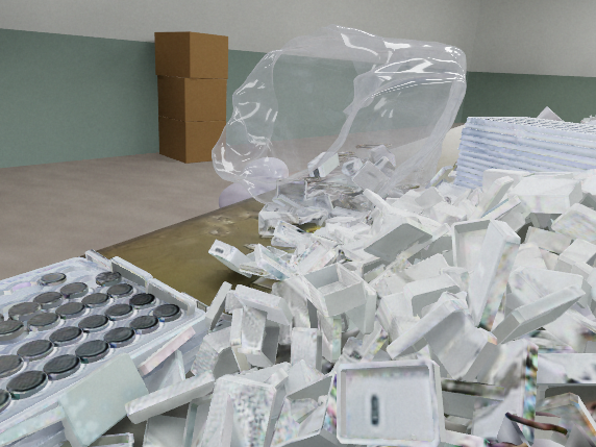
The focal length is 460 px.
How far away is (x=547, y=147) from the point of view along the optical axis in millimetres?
349

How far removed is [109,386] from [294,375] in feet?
0.20

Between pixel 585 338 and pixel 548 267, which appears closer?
pixel 585 338

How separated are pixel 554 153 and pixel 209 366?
0.30 m

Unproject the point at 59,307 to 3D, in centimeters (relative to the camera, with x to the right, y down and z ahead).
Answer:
(-9.8, 3.5, 18.8)

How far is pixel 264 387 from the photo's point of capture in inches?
5.53

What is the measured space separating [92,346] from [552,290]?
0.530 ft

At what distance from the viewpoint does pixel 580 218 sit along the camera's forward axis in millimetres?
198

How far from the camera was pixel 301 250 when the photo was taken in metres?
0.29

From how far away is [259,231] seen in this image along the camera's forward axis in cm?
35.3

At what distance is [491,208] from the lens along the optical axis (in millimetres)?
235

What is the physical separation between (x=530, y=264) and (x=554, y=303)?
0.271ft

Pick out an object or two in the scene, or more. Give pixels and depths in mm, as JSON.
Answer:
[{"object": "clear plastic bag", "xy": [393, 132], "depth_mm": 340}, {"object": "white plastic case", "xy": [226, 251], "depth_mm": 267}]

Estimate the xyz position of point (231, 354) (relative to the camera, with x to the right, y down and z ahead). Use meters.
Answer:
(-0.028, 0.055, 0.195)

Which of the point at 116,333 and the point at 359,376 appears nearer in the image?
the point at 359,376

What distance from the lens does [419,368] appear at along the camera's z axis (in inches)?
4.46

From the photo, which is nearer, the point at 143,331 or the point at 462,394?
the point at 462,394

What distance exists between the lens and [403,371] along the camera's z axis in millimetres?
115
